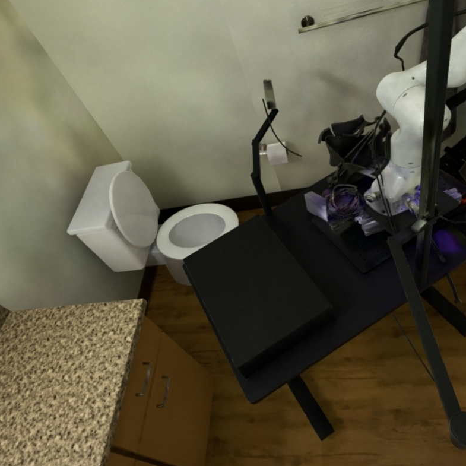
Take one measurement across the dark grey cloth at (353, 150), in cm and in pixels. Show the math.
Actual size ≈ 22.5 cm
Edge pixels: (347, 121), (359, 179)
Size in the image = √((359 - 347)² + (179 - 121)²) = 59 px
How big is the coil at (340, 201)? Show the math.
Actual size ≈ 12.2 cm
Edge pixels: (327, 206), (361, 196)
Size in the image = √((361 - 327)² + (206 - 196)²) = 35 px
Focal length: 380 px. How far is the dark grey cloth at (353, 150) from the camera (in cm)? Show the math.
Depth = focal length · actual size / size in the image = 380 · 22.5 / 59 = 144.9 cm
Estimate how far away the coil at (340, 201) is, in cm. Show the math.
Depth = focal length · actual size / size in the image = 380 · 12.2 / 35 = 132.5 cm
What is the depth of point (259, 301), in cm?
115.2
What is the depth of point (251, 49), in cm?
171.7
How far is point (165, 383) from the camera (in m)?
1.361
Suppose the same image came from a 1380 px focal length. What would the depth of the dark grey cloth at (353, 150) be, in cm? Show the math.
Depth = focal length · actual size / size in the image = 1380 · 22.5 / 59 = 526.3 cm
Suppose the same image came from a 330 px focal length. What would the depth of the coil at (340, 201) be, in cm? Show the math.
Depth = focal length · actual size / size in the image = 330 · 12.2 / 35 = 115.0 cm
